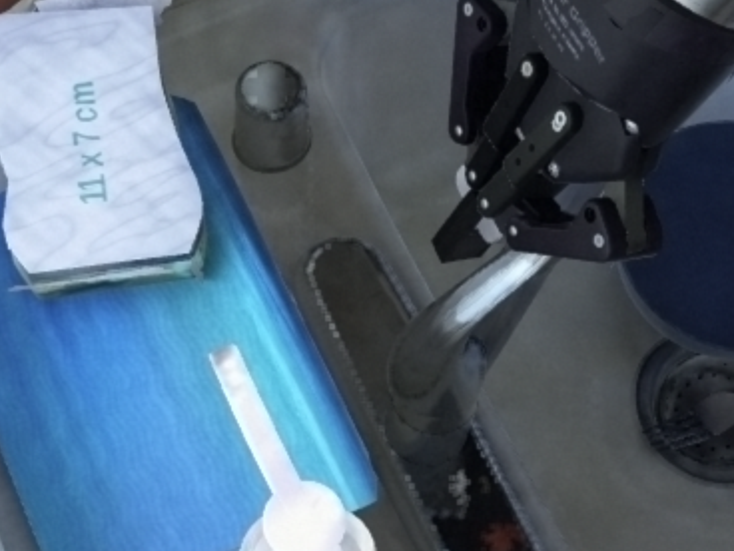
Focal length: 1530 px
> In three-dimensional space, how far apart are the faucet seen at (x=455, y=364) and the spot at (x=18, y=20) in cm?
24.5
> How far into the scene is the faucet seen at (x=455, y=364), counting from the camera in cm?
69.5
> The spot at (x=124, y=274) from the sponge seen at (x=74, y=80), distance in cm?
8.6
